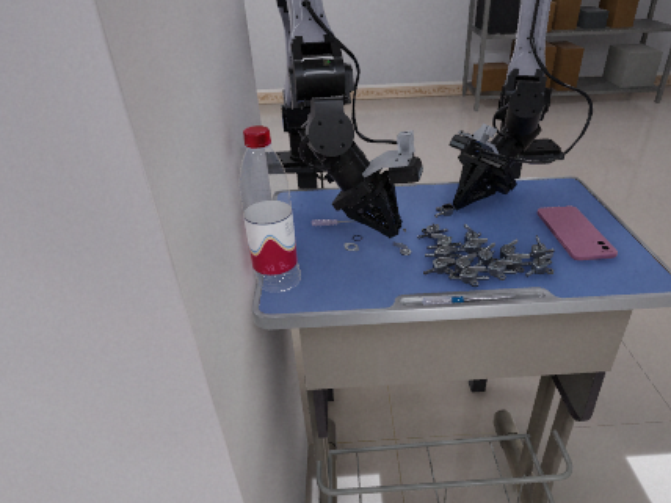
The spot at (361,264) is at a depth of 2.5 ft.
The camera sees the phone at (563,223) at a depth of 2.7 ft.
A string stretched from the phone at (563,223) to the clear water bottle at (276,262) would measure 1.6 ft.
